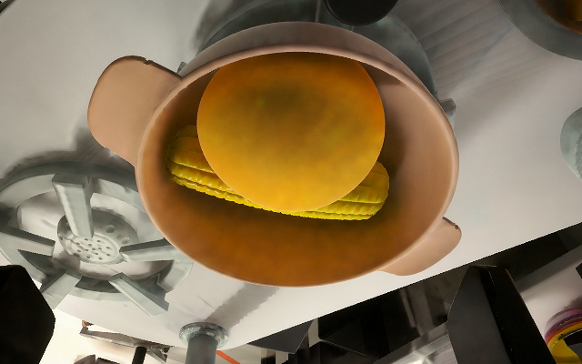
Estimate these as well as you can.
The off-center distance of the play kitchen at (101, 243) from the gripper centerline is 11.6 cm to the left.
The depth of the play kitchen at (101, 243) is 28.3 cm.
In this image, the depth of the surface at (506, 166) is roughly 25.8 cm.
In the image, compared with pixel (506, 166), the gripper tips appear lower.
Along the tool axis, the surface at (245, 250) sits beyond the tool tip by 7.2 cm.
